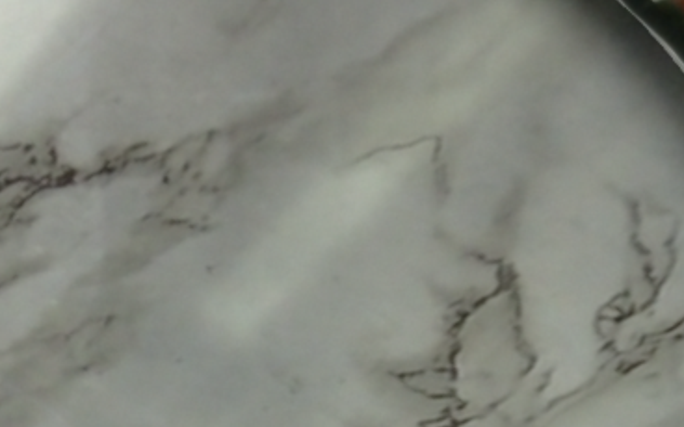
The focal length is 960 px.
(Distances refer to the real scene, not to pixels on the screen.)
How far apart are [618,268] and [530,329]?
0.02 m

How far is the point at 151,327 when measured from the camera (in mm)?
173

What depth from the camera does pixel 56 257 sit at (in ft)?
0.54

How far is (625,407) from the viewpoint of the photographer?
0.18m

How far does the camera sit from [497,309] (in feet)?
0.57

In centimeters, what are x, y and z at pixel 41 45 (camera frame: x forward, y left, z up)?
(14.8, 4.7, 2.7)

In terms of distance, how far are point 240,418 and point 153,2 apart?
8.1cm

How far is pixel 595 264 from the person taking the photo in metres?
0.17

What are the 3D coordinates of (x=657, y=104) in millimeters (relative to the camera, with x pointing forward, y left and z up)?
(156, -50, 18)

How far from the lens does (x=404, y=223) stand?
16.4 cm

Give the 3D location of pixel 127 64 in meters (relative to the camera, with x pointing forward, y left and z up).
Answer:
(0.149, 0.034, 0.024)

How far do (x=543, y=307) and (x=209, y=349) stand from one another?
61 mm

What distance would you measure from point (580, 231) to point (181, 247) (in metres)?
0.07

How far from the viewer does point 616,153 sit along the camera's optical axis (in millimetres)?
159

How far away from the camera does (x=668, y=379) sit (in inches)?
7.12

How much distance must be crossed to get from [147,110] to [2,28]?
0.085ft

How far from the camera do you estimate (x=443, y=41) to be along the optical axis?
150 millimetres

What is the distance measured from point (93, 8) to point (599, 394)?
0.11 metres
